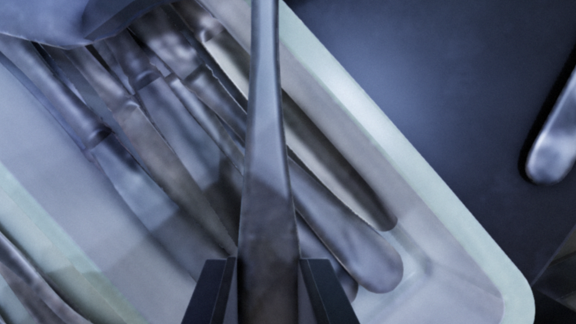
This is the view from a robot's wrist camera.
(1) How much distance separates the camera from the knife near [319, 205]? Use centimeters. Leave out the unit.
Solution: 14.6
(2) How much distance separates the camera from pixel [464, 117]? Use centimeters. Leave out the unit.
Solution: 16.0
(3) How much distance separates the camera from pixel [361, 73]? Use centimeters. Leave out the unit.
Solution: 15.7
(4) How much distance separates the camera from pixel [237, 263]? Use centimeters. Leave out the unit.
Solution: 8.2
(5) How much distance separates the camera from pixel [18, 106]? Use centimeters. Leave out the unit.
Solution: 13.3
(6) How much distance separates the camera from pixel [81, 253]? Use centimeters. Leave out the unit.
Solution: 11.1
